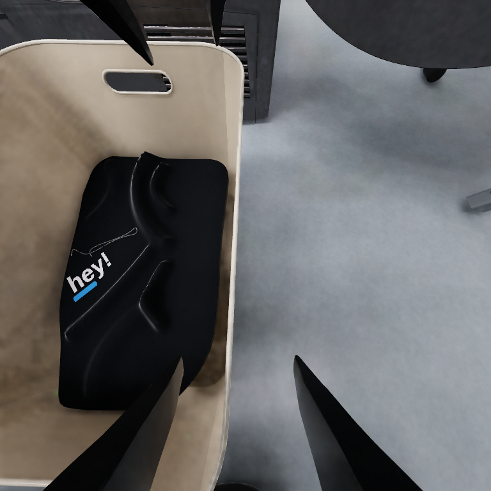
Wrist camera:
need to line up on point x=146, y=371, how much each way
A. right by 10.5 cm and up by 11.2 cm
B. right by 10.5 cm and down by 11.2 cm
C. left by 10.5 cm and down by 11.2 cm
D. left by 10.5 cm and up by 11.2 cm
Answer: C. left by 10.5 cm and down by 11.2 cm
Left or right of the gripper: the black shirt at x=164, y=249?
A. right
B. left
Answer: B. left
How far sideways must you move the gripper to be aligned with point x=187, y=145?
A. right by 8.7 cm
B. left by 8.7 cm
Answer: B. left by 8.7 cm
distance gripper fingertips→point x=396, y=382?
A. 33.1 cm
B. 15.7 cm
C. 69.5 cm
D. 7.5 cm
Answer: A. 33.1 cm
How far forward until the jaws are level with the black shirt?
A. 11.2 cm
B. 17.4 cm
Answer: B. 17.4 cm
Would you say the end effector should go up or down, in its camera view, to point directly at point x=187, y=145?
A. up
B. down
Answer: A. up
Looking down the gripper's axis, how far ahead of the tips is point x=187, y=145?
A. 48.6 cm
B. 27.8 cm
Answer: B. 27.8 cm
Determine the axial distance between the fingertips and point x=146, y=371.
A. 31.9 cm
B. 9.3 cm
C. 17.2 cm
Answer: B. 9.3 cm
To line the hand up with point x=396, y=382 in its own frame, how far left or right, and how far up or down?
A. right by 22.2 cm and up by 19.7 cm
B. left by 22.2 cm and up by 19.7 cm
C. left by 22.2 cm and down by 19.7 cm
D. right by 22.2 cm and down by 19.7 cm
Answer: D. right by 22.2 cm and down by 19.7 cm
